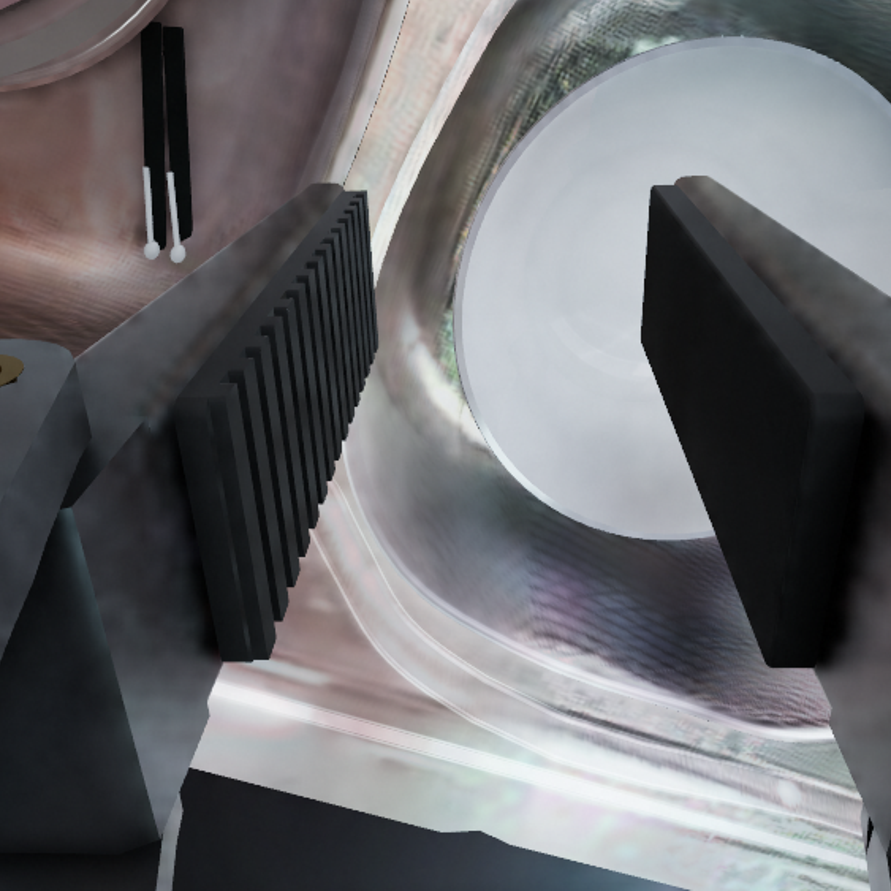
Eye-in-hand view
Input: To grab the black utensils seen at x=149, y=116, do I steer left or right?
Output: left
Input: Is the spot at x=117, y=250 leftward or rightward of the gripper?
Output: left
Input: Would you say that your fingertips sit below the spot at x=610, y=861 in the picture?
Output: no
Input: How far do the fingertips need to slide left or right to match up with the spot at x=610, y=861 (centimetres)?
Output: 4.4 centimetres right
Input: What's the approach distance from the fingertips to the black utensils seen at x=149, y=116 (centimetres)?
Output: 27.9 centimetres
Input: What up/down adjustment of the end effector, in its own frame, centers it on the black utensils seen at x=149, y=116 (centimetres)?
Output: 1.7 centimetres down
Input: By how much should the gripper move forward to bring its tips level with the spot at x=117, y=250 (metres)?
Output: 0.271 metres
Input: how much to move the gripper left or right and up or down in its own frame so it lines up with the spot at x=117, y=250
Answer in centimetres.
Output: 17.0 centimetres left, then 7.2 centimetres down
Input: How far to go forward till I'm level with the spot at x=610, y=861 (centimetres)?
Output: 11.5 centimetres
